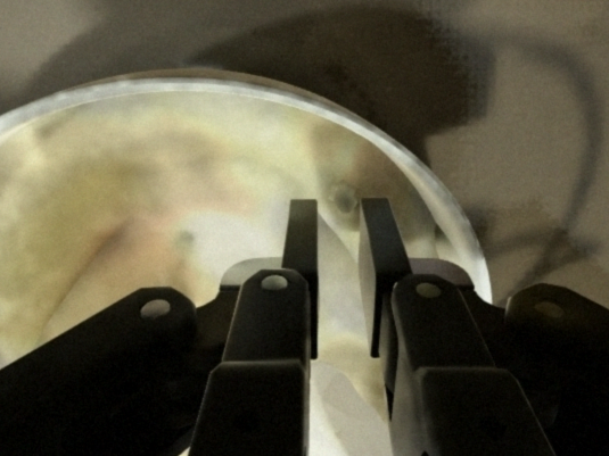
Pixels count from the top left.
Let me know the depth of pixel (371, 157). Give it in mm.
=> I'd estimate 127 mm.
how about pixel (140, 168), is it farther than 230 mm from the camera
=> No
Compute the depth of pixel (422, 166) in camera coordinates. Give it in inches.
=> 4.2 in or so.
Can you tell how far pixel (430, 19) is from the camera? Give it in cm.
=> It's roughly 15.6 cm from the lens.
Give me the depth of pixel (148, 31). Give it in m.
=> 0.146 m or so.
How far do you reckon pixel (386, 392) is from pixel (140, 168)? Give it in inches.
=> They're about 3.6 in apart.
